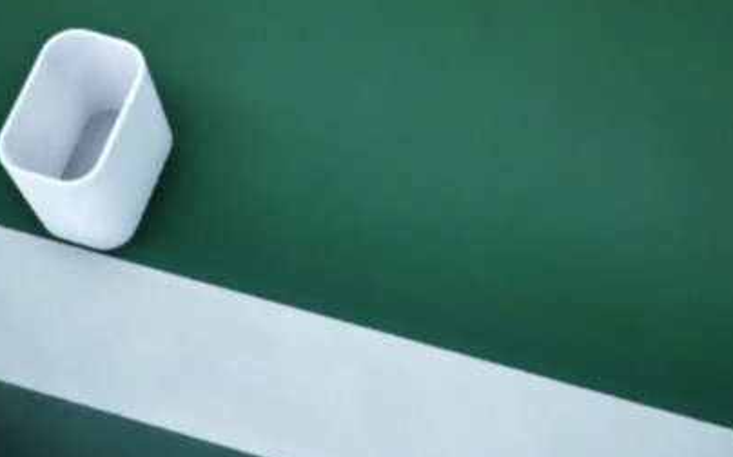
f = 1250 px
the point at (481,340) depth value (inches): 13.0
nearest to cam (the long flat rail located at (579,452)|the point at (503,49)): long flat rail located at (579,452)
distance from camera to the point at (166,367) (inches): 12.9
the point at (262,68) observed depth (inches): 14.3
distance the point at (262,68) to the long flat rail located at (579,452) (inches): 5.6
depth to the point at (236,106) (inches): 14.1
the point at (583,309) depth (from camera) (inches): 13.1
